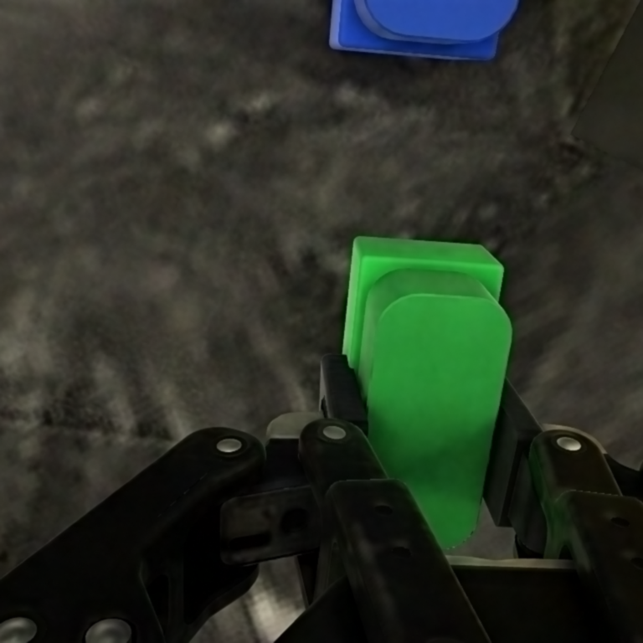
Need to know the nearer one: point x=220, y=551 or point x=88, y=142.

Pretty sure it's point x=220, y=551.

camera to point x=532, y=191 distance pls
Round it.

It's roughly 0.19 m from the lens.

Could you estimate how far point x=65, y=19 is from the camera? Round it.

0.17 m, roughly.

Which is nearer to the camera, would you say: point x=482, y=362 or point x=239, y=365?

point x=482, y=362

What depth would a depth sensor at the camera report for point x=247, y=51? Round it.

It's 0.18 m away.

